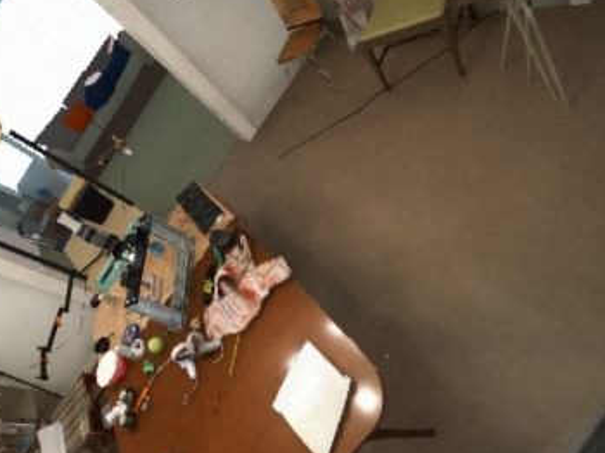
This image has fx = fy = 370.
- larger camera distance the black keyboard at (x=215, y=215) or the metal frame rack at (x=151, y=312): The black keyboard
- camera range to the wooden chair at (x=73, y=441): 7 ft
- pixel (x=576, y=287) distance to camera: 5 ft
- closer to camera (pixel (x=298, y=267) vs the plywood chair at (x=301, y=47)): Pixel (x=298, y=267)
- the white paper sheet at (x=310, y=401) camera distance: 3 ft
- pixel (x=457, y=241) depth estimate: 6 ft
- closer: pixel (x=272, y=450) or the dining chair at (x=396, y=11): Pixel (x=272, y=450)
